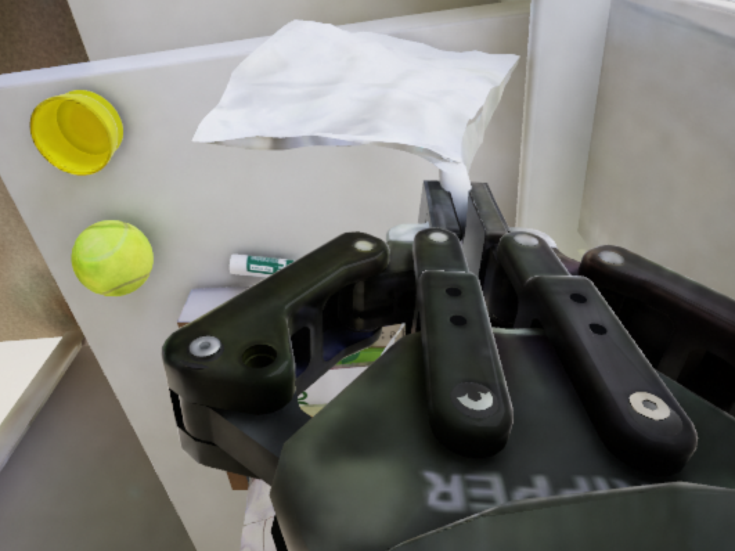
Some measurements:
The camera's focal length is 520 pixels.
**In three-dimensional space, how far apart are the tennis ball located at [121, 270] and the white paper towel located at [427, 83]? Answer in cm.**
30 centimeters

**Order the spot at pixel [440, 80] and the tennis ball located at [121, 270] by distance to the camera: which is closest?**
the spot at pixel [440, 80]

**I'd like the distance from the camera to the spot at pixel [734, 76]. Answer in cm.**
20 centimeters

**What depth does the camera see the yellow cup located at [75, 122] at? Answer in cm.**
39 centimeters

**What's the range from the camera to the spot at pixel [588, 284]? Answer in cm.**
11 centimeters

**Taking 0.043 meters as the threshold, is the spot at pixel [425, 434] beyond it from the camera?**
yes

